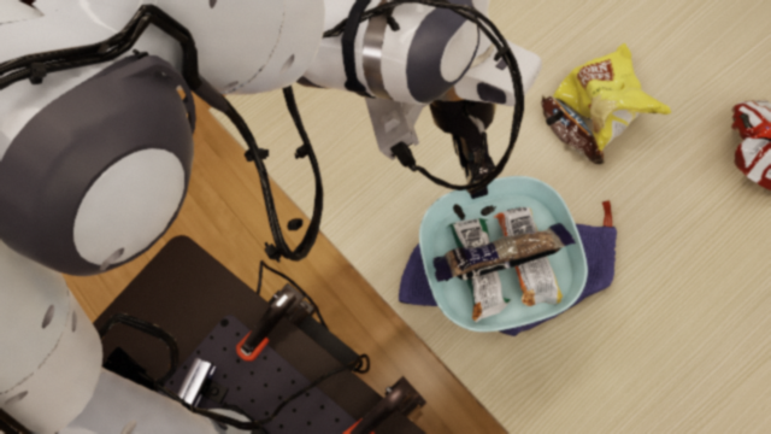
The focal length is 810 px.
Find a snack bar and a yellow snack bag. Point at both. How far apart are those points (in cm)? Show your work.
Snack bar: at (498, 259), depth ≈ 92.1 cm
Yellow snack bag: at (588, 86), depth ≈ 110.4 cm
Offset in the image plane ≈ 27.2 cm
Depth offset = 110.4 - 92.1 = 18.3 cm
Distance = sqrt(offset in the image plane^2 + depth offset^2) = sqrt(27.2^2 + 18.3^2) = 32.8 cm
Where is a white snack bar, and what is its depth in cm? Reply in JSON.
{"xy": [484, 303], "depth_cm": 93.7}
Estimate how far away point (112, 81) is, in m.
0.39
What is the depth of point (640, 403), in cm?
100.0
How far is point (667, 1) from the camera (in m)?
1.21
